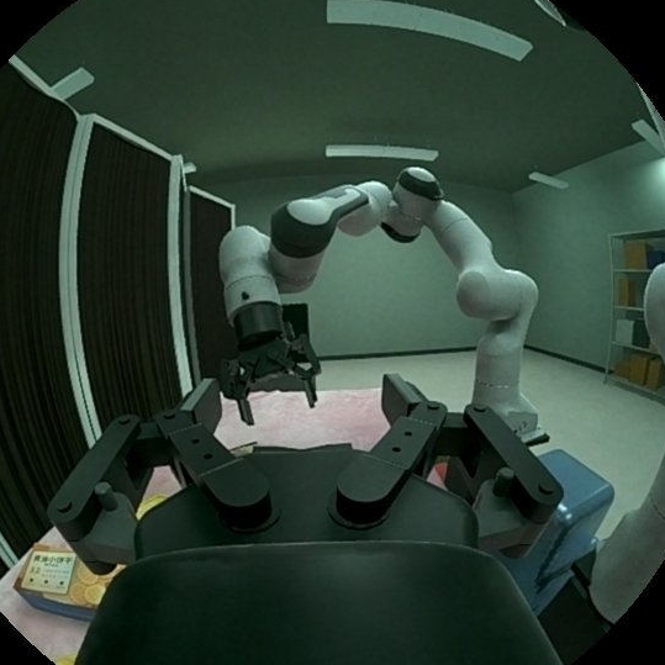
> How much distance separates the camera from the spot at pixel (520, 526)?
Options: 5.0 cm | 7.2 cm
5.0 cm
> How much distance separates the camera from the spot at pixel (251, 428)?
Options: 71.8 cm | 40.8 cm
71.8 cm
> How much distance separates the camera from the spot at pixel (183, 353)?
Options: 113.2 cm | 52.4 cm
113.2 cm
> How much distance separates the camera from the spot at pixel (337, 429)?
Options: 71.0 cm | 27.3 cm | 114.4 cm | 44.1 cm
71.0 cm
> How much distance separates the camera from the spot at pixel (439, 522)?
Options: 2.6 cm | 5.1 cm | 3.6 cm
5.1 cm
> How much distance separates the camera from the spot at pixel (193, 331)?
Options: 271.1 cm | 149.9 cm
149.9 cm
